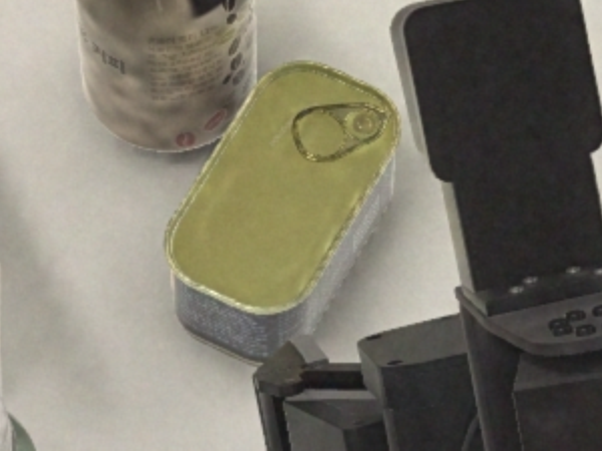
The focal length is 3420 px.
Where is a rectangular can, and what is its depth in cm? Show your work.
Location: (227, 249)
Opposite edges: (202, 342), (358, 78)
Apparent size = sqrt((358 - 202)^2 + (342 - 78)^2) = 307 px
Actual size: about 11.1 cm
Depth = focal length * actual size / apparent size = 3420 * 11.1 / 307 = 123.7 cm
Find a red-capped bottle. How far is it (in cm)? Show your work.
Location: (187, 83)
Opposite edges: (78, 33), (254, 23)
Apparent size = sqrt((254 - 78)^2 + (33 - 23)^2) = 176 px
Actual size: about 6.3 cm
Depth = focal length * actual size / apparent size = 3420 * 6.3 / 176 = 122.4 cm
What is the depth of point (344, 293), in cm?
124.7
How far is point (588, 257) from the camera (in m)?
0.879
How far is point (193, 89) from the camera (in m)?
1.231
